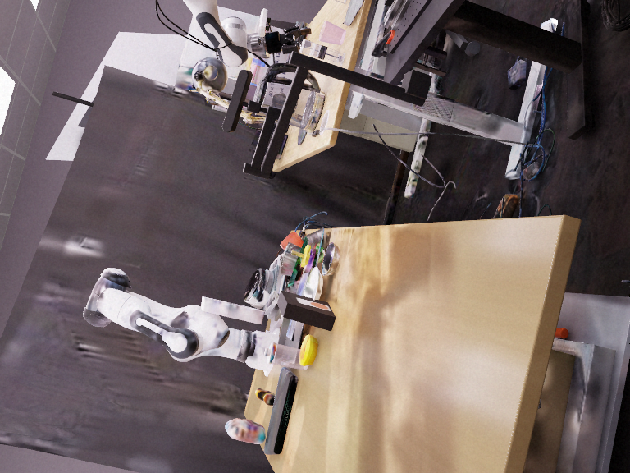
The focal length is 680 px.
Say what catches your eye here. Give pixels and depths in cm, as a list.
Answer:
- long rectangular bar (285, 401): 215.8 cm
- pinkish-white oval packet (244, 431): 223.1 cm
- black carton (320, 317): 195.5 cm
- white black rounded appliance (254, 296): 254.6 cm

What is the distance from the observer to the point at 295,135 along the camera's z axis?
290.7 centimetres

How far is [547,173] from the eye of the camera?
91.06 inches

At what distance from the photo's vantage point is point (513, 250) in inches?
43.96

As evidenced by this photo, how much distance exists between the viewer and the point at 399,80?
1.975m

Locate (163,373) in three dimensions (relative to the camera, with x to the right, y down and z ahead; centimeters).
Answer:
(-76.6, 69.1, 343.0)

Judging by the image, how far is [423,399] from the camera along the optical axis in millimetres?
1289

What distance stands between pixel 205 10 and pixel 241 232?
1498 millimetres

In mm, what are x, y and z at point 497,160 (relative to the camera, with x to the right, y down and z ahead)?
(724, -301, 2688)

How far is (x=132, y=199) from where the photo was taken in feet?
11.102

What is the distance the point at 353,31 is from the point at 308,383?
1186mm

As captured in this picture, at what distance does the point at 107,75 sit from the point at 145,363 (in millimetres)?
1442

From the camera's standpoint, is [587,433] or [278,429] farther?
[278,429]

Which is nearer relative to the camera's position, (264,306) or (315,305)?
(315,305)

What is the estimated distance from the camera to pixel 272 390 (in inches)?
97.41

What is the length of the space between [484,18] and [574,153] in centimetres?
52.2

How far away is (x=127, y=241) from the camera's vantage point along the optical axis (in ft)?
11.086

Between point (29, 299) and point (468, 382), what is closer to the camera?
point (468, 382)
